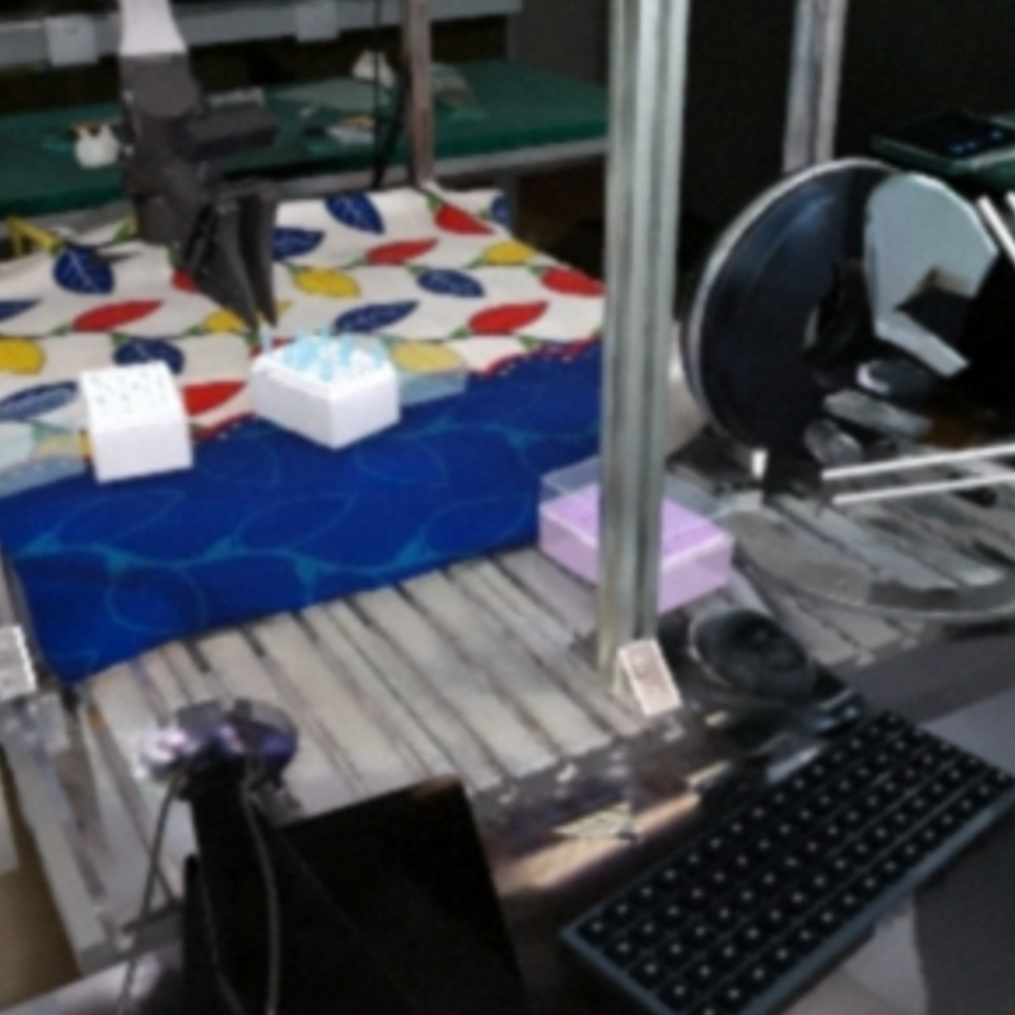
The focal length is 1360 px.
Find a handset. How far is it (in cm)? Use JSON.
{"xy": [957, 138], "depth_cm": 207.1}
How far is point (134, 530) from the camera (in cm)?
110.7
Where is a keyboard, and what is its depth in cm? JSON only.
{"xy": [726, 929], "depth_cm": 69.7}
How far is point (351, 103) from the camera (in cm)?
257.9
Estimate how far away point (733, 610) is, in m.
0.915
